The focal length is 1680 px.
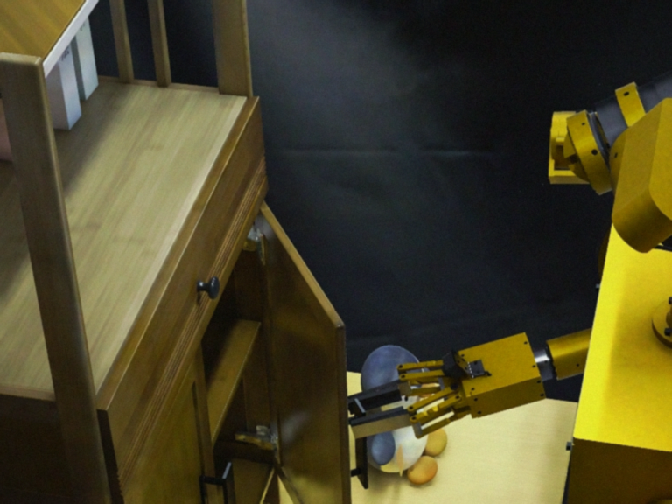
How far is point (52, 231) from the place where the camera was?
4.836 feet

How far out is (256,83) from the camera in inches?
108.35

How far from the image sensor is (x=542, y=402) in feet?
8.579

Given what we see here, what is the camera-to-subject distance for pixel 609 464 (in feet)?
4.377

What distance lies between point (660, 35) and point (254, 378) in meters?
0.832

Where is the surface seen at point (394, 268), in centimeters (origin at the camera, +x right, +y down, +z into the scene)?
(10.2, 2.8, 294.5)

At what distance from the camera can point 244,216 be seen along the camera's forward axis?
2.023 m

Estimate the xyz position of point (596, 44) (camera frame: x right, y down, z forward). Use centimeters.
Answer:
(40.3, -32.2, 259.9)

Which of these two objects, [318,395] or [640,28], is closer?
[318,395]

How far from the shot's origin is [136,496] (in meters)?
1.735

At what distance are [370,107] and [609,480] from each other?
57.73 inches

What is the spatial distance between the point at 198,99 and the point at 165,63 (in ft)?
0.192

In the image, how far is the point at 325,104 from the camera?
2.752 metres

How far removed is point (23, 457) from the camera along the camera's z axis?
167.1cm

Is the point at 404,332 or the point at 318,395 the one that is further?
the point at 404,332

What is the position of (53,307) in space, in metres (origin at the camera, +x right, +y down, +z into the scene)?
(-0.257, 0.051, 1.531)

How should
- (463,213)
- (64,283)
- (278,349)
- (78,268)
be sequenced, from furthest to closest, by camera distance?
(463,213) → (278,349) → (78,268) → (64,283)

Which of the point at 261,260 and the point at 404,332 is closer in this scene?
the point at 261,260

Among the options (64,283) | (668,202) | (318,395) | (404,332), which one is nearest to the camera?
(668,202)

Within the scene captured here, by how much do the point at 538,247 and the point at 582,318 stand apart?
0.173 metres

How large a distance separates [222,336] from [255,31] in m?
0.666

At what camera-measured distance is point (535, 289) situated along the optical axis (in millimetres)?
2924

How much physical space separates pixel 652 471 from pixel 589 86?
1.398 m
